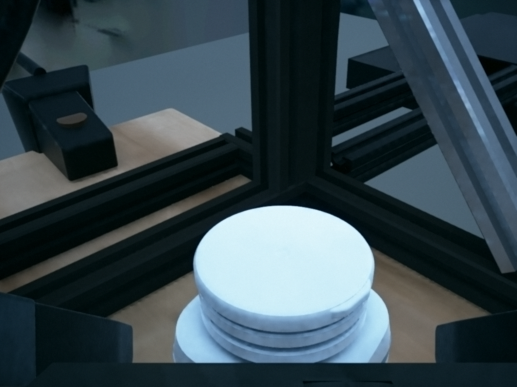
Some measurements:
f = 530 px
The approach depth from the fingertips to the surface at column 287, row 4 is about 83mm.
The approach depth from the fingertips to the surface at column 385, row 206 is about 118mm.
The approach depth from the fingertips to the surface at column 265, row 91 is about 111mm.
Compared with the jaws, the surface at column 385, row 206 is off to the right.
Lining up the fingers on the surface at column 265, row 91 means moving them 3mm to the left and 83mm up.
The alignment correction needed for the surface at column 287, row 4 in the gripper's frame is 5mm to the right and 114mm up.
